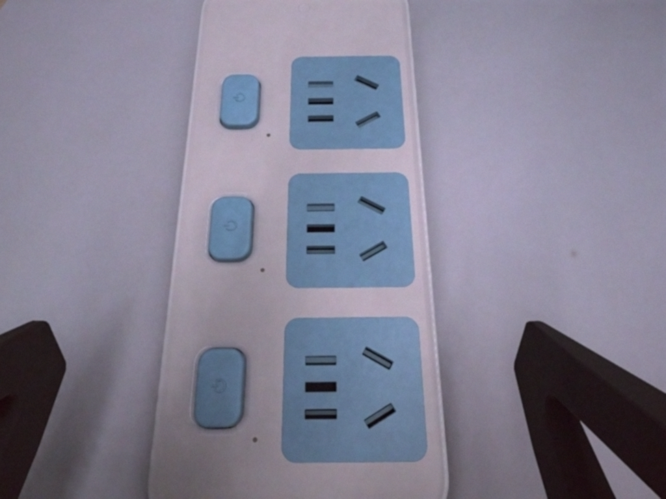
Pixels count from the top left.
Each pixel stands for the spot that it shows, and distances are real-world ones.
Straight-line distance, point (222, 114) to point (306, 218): 4.2 centimetres.
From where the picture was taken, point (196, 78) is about 14.3 centimetres away.
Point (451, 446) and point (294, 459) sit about 5.2 centimetres from each other.
